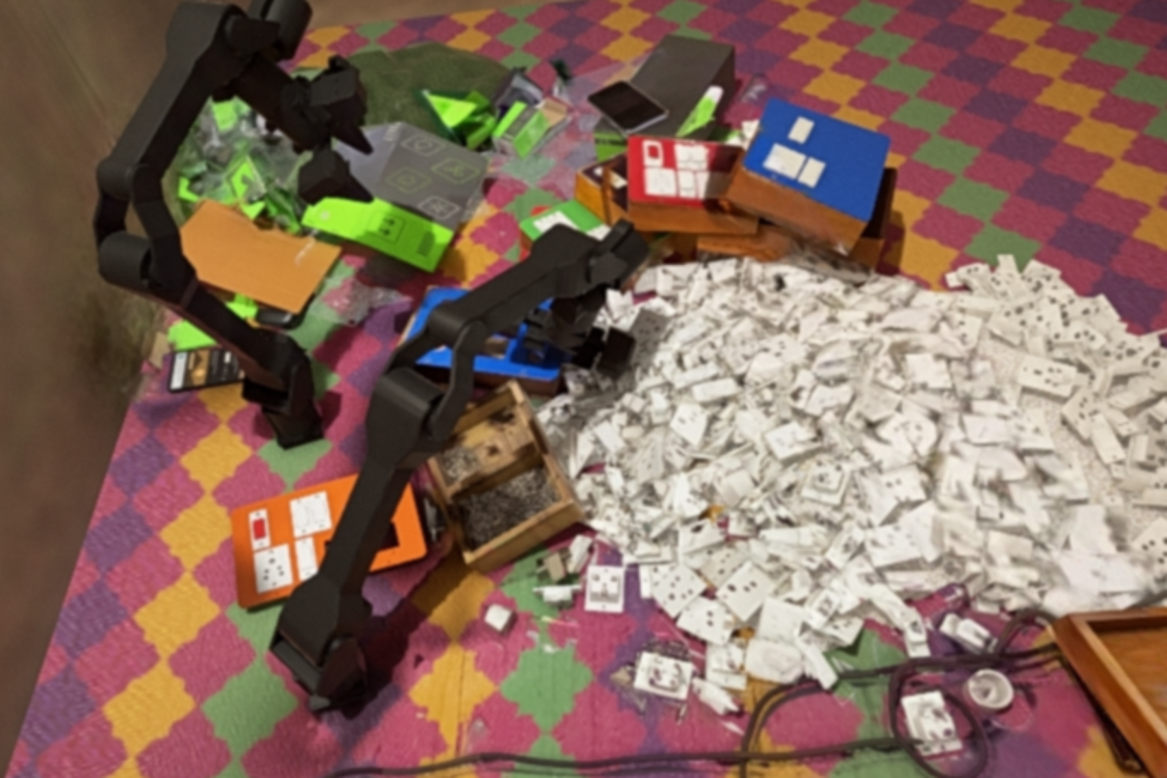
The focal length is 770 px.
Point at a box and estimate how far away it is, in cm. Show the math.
Location: (839, 159)
Opposite edges: (748, 144), (876, 199)
Apparent span = √((876 - 748)² + (199 - 144)²) = 139 px
Physical span ≈ 17.3 cm
Distance = focal length × physical span / apparent span = 770 × 17.3 / 139 = 95.8 cm
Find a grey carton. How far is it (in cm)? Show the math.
Location: (694, 96)
Opposite edges: (631, 77), (710, 134)
Apparent span = √((710 - 631)² + (134 - 77)²) = 97 px
Physical span ≈ 17.6 cm
Distance = focal length × physical span / apparent span = 770 × 17.6 / 97 = 139.7 cm
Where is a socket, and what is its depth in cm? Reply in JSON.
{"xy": [680, 594], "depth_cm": 87.8}
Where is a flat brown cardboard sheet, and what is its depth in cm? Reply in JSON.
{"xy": [279, 279], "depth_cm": 127.6}
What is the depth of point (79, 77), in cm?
115.3
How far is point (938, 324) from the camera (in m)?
0.992
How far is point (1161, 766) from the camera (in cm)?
70.3
